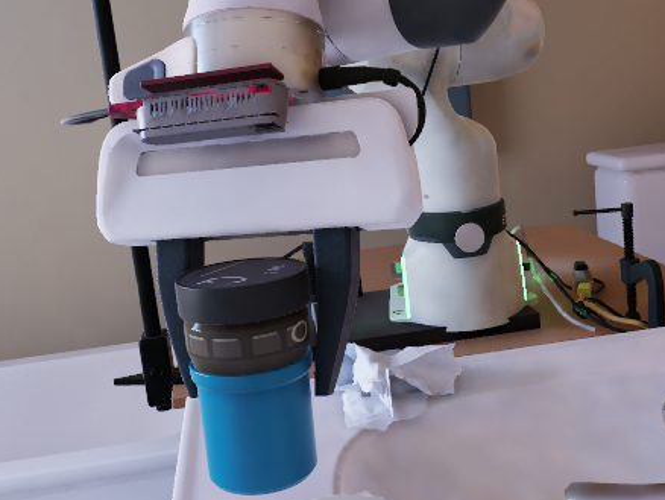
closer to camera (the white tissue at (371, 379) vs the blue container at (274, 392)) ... the blue container
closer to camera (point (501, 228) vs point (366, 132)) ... point (366, 132)
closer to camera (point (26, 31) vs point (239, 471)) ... point (239, 471)
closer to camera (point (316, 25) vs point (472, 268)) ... point (316, 25)
